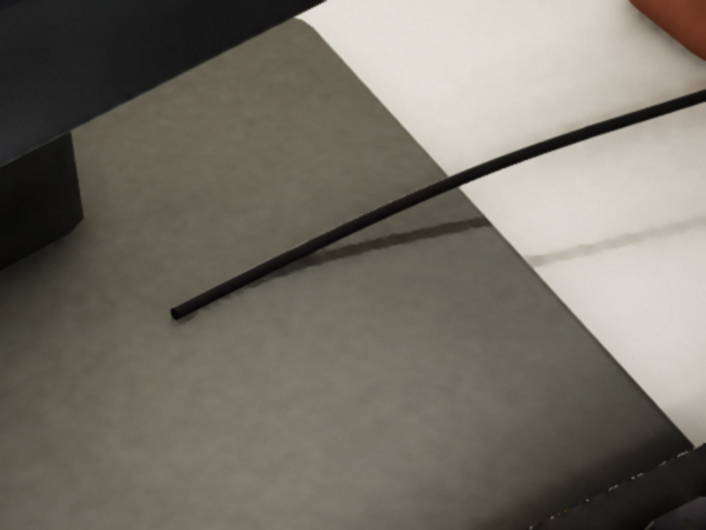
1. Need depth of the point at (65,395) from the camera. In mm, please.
Roughly 412 millimeters.
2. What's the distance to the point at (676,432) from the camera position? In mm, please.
Roughly 403 millimeters.
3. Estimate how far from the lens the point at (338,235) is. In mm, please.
Roughly 446 millimeters.
